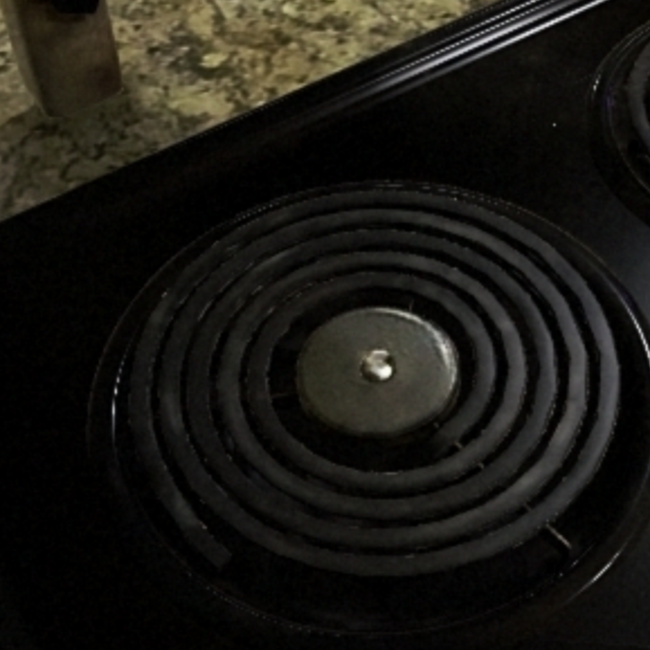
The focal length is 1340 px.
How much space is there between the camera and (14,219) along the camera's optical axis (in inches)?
23.08

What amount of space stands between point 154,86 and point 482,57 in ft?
0.64

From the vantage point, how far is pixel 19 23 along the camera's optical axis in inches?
25.52

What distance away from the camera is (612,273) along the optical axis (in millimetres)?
554

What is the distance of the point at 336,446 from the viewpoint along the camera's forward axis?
1.809ft

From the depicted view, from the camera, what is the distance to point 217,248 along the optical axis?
0.56 m

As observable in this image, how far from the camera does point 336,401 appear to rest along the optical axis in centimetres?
51.2

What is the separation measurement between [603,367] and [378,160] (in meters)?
0.15

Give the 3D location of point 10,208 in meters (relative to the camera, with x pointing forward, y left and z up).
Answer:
(0.686, 0.161, 0.060)

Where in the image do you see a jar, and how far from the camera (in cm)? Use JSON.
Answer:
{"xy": [64, 48], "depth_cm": 66.4}

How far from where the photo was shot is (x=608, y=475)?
50.4 cm

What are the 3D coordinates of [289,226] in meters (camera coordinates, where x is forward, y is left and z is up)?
(0.567, 0.015, 0.042)

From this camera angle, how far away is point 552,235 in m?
0.57
